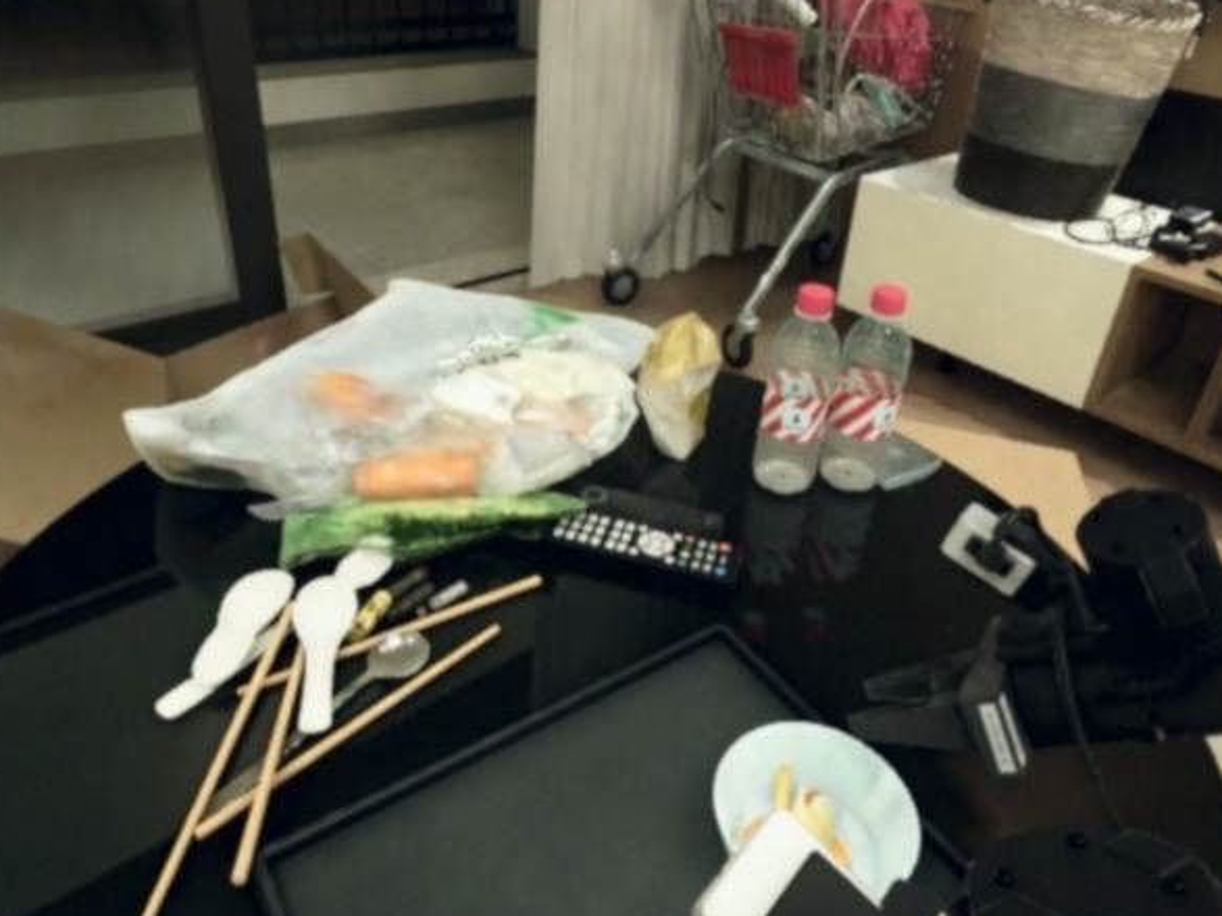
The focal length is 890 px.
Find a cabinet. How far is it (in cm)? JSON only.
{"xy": [1004, 327], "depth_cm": 176.3}
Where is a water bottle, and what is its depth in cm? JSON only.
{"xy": [796, 436], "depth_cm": 82.6}
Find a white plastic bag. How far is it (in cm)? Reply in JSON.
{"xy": [342, 394], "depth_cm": 79.9}
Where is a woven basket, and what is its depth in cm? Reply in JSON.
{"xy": [1081, 94], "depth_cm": 158.4}
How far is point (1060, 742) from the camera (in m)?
0.470
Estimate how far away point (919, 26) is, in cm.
204.5
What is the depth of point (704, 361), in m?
0.958
